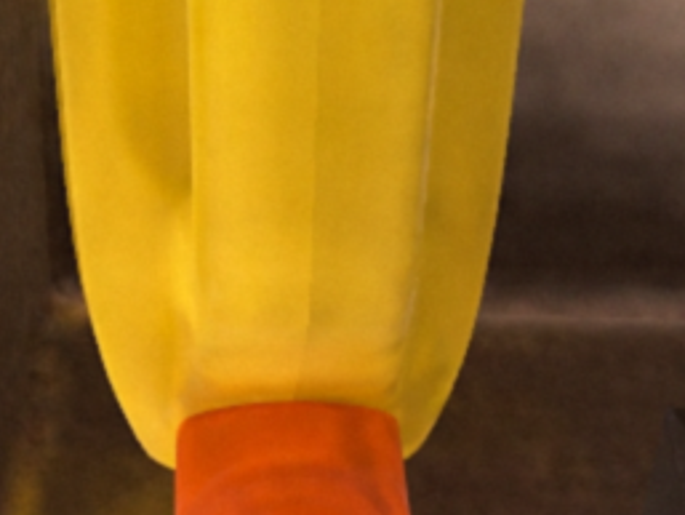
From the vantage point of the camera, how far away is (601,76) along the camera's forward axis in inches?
14.53

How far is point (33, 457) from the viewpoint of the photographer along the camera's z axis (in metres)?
0.352

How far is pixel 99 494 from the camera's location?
1.130 ft

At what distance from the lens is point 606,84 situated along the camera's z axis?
1.216ft

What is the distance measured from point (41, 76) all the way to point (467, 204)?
0.209 meters

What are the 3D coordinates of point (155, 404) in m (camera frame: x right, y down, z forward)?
(-0.028, 0.021, 0.191)

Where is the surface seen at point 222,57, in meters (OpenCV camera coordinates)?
(-0.011, -0.018, 0.115)

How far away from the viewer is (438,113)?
0.166 metres

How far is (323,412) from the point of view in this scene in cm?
17.7

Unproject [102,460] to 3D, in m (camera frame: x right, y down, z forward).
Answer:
(-0.066, 0.055, 0.354)

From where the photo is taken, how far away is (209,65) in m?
0.116

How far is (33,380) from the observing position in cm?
37.2

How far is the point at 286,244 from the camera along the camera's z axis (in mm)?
128

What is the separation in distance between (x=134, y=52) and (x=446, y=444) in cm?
23.0
